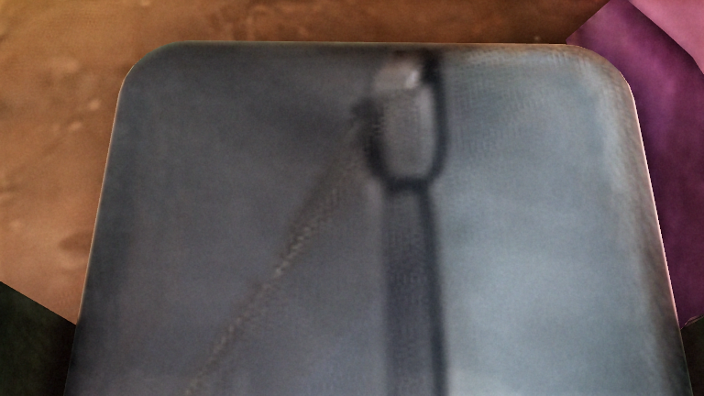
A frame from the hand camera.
proximity winner the spot at (676,113) vs the spot at (514,203)	spot at (514,203)
distance from camera to the spot at (399,71) (inches)	3.5
straight-line distance the spot at (514,203) to the spot at (348,95) (inches)	1.0
greater camera distance (the spot at (335,3), the spot at (348,95))	spot at (335,3)
